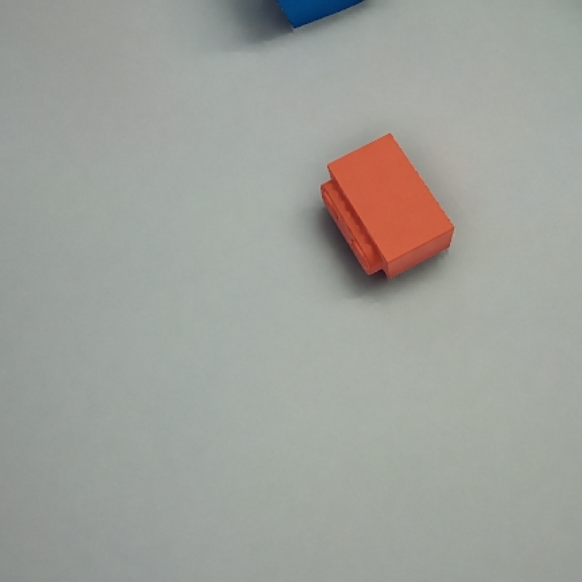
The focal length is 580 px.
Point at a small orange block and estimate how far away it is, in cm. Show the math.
Position in the image: (380, 201)
Endpoints: (350, 152), (418, 263)
Span in the image = √((418 − 350)² + (263 − 152)²) = 130 px
Real span ≈ 3.4 cm
Depth = focal length × real span / span in the image = 580 × 3.4 / 130 = 15.2 cm
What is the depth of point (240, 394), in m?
0.147
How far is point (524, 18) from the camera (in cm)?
17.9
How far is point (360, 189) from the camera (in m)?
0.146
